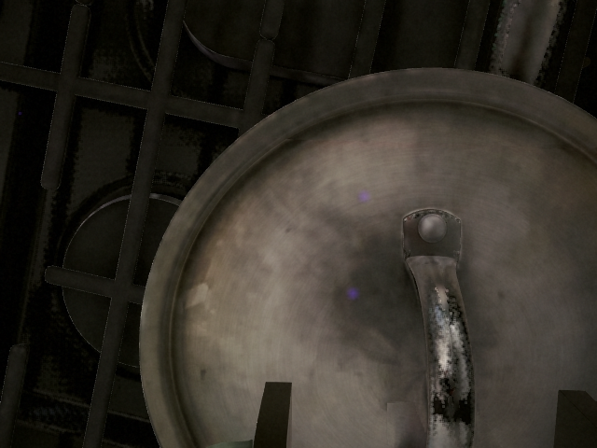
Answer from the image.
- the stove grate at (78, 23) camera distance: 32.1 centimetres
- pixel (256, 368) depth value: 20.8 centimetres
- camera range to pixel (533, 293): 19.9 centimetres
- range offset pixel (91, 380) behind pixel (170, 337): 18.2 centimetres
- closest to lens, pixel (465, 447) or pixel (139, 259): pixel (465, 447)
